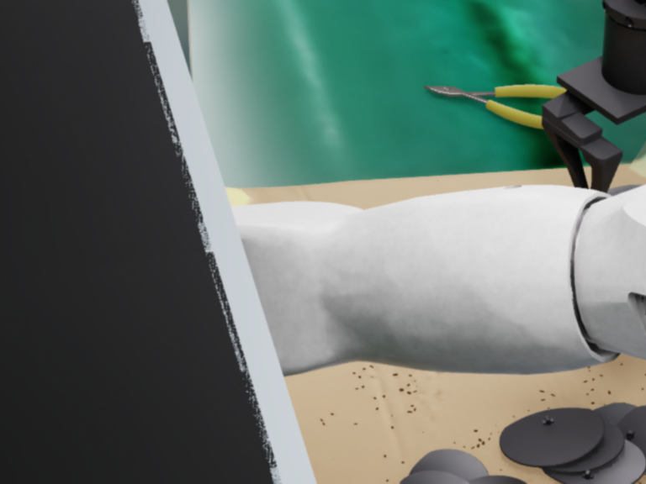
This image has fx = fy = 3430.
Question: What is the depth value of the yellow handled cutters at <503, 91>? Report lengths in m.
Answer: ~2.64 meters

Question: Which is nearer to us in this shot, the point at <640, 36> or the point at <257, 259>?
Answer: the point at <257, 259>

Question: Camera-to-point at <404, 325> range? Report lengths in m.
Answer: ~1.91 meters

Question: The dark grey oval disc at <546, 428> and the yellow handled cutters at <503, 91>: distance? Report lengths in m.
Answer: ~0.41 meters

